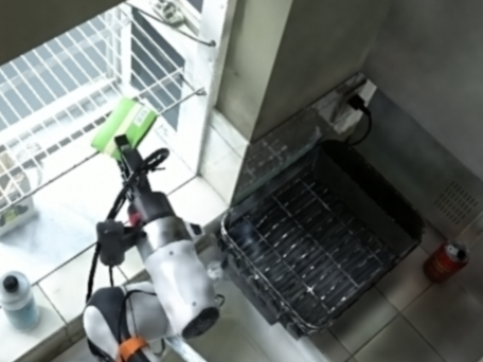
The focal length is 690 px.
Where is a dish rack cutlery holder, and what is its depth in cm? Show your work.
Pixel: (382, 213)
Endpoints: (318, 147), (415, 243)
Size in pixels = √((415 − 318)² + (243 − 147)²) = 136 px
Actual size ≈ 29.4 cm
Distance from the camera = focal length × actual size ÷ size in pixels = 690 × 29.4 ÷ 136 = 149.2 cm
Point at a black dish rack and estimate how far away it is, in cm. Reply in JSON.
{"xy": [291, 168], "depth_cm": 160.7}
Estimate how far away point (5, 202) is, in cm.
137.7
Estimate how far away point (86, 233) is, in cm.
149.3
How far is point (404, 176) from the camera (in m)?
1.641
